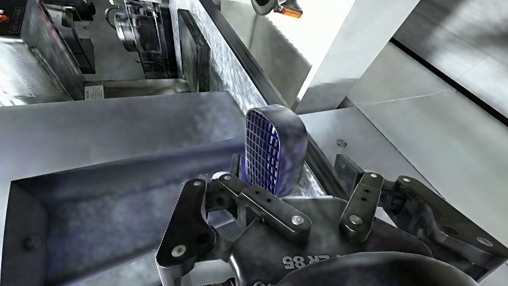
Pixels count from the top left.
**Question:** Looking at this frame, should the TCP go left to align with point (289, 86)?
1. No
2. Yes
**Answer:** 1. No

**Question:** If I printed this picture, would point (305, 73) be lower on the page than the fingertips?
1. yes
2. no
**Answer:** 2. no

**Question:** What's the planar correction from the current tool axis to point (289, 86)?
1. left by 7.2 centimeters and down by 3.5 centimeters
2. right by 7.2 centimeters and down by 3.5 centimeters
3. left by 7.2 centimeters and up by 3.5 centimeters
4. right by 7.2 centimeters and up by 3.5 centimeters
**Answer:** 4. right by 7.2 centimeters and up by 3.5 centimeters

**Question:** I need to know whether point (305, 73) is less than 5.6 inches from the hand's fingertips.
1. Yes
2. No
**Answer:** 2. No

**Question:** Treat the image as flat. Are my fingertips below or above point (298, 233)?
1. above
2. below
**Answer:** 1. above

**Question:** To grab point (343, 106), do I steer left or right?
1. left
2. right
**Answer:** 2. right

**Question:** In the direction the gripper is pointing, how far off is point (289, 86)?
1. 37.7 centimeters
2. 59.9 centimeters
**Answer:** 1. 37.7 centimeters

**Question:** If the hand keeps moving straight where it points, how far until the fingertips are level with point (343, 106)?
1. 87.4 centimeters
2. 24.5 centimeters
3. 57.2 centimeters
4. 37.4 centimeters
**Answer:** 2. 24.5 centimeters

